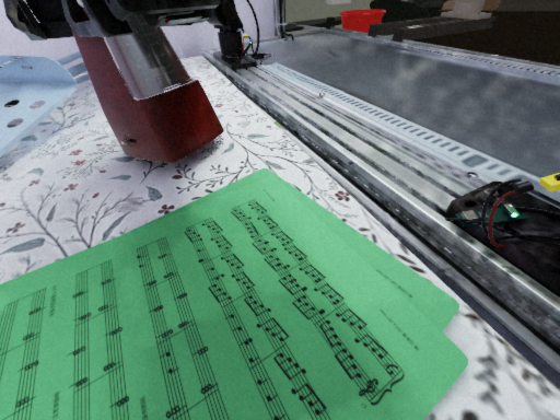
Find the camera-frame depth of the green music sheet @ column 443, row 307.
That's 0.145 meters.
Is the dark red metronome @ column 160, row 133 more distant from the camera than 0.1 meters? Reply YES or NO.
YES
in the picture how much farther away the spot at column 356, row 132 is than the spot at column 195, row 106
The spot at column 356, row 132 sits 0.057 meters further back.
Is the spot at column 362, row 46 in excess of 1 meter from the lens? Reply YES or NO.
NO
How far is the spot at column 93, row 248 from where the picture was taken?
About 0.195 meters from the camera.
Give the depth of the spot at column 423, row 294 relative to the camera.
About 0.152 meters.
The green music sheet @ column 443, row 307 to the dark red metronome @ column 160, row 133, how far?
It comes to 0.280 meters.
